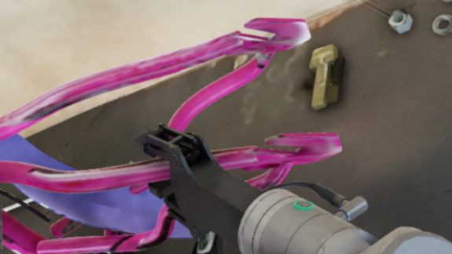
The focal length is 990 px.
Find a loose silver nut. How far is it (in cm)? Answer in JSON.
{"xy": [394, 16], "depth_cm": 104.6}
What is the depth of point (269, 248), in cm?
66.5
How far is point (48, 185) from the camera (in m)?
0.814
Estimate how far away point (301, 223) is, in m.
0.654
